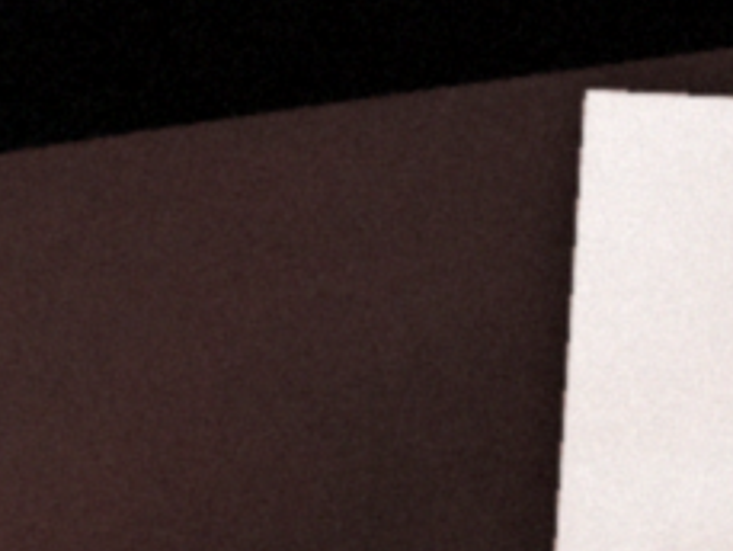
1. Which one is closer up, pixel [315, 100] or pixel [676, 213]?
A. pixel [315, 100] B. pixel [676, 213]
B
2. How far back from the lens is pixel [568, 116]?
A. 29.9 centimetres B. 55.6 centimetres
A
3. the depth at pixel [504, 337]?
A. 5.9 centimetres B. 12.9 centimetres C. 28.1 centimetres D. 61.0 centimetres
C
4. At what distance from the camera does pixel [628, 395] appear?
A. 26.7 centimetres B. 57.3 centimetres
A
5. Could you tell me how far apart pixel [568, 116] and pixel [676, 213] really are?
A. 1.4 centimetres B. 5.8 centimetres C. 11.9 centimetres D. 2.8 centimetres
D
6. please estimate depth for pixel [683, 421]
A. 37.3 centimetres B. 52.6 centimetres C. 26.5 centimetres D. 18.8 centimetres
C
